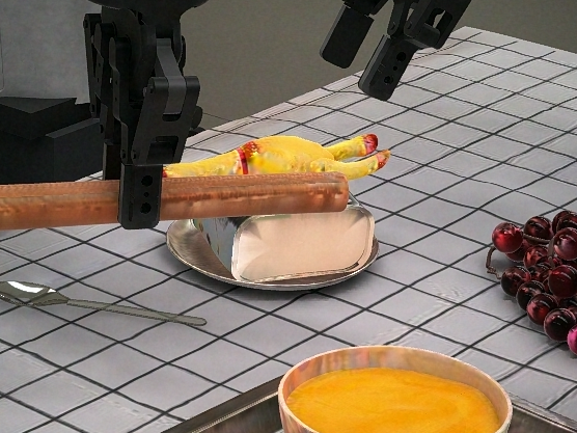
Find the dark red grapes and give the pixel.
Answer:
(567, 310)

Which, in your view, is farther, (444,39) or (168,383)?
(444,39)

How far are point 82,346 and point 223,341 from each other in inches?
3.29

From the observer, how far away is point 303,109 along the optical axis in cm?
161.6

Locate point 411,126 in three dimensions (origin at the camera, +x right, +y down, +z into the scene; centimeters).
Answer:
(9.4, -6.9, 159.7)

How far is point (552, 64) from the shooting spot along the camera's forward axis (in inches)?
69.35

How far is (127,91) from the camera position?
1099 mm

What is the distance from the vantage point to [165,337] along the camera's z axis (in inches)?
48.14

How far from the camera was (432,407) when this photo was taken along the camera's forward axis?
106.1cm

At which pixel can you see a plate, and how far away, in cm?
[181, 246], 133.9 cm

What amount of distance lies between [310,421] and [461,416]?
0.078 m

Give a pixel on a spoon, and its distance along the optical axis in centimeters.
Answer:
(8, 291), 126.2 centimeters

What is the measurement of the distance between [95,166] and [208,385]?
0.443m

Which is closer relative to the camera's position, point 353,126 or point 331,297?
point 331,297

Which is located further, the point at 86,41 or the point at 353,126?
the point at 353,126

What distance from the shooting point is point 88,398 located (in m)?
1.146

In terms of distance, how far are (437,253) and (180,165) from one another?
18.7 cm

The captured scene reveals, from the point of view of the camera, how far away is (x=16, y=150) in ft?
5.103

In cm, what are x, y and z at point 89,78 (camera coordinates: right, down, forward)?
(-11.2, -7.7, 116.5)

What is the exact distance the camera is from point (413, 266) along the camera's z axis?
1344mm
